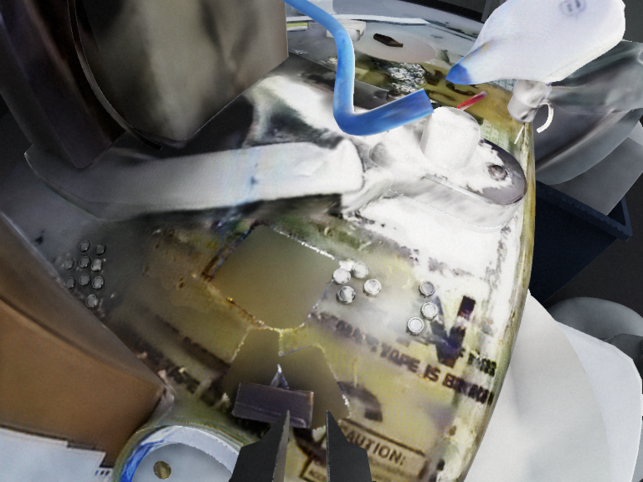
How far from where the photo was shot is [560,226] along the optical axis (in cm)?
68.3

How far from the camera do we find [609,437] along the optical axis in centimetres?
19.3

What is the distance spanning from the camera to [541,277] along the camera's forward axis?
84.6cm

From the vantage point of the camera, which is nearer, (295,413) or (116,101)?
(295,413)

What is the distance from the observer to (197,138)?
234 millimetres

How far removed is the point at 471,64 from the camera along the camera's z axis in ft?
0.28

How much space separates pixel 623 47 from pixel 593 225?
19.91 inches

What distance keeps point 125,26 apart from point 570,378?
0.43 meters

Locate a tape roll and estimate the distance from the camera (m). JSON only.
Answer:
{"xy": [228, 458], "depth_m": 0.121}

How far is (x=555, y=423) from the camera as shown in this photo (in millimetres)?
199

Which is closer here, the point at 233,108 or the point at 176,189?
the point at 176,189

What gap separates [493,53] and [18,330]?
0.16 m

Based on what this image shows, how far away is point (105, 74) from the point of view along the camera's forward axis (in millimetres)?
191

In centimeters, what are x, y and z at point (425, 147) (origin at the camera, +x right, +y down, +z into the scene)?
(7.0, -6.3, 20.8)

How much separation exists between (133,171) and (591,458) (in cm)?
45.7

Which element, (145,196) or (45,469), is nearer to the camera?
(45,469)

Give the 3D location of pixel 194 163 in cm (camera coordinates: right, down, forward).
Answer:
(-9.1, -5.5, 21.9)

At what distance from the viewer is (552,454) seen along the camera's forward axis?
7.34 inches
